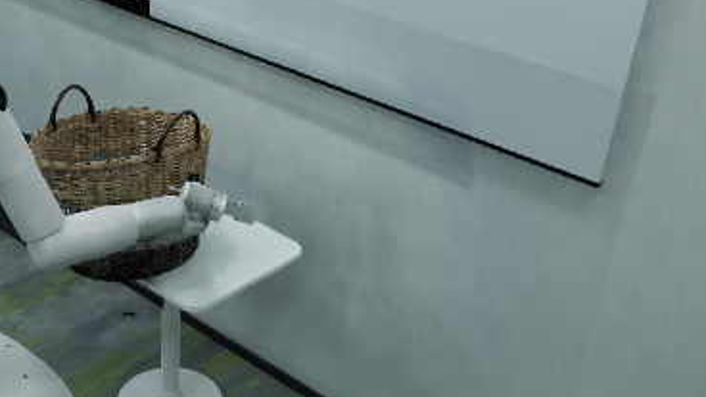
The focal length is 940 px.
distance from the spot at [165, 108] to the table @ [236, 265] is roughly 0.7 metres
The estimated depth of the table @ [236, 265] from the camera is 2.3 metres.
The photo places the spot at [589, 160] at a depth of 1.9 metres.
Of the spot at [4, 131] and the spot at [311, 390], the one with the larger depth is the spot at [311, 390].
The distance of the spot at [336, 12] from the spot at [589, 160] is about 0.7 metres.
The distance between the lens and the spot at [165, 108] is 2.7 metres.
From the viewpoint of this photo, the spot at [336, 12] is 2.2 metres away.
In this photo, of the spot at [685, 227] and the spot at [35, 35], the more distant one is the spot at [35, 35].
